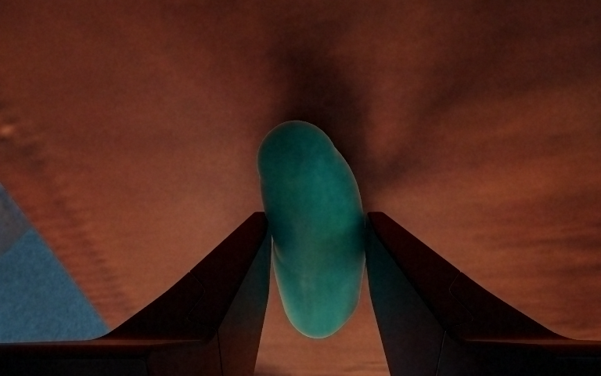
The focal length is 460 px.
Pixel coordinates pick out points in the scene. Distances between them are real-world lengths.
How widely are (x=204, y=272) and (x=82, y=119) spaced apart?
0.220ft

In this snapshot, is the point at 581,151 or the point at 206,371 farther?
the point at 581,151

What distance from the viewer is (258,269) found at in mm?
96

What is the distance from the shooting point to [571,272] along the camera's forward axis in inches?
5.21

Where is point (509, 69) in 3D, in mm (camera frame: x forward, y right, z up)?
(99, 45, 26)

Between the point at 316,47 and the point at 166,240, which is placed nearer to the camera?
the point at 316,47

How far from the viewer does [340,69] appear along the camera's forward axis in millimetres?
105

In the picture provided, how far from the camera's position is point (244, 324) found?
0.284ft

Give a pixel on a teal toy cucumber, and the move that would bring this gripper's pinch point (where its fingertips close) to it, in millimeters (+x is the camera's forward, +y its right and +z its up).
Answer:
[301, 185], offset (-22, -3, 12)

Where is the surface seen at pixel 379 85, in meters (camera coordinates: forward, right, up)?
(0.106, 0.018, 0.024)

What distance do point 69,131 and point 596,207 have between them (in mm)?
142

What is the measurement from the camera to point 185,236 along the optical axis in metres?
0.148

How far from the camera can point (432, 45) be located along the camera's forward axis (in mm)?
98

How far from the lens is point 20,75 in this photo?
11.9 centimetres

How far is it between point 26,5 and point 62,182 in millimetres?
54

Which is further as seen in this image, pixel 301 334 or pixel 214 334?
pixel 301 334

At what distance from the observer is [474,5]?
92 mm

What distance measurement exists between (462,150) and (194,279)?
7.1cm
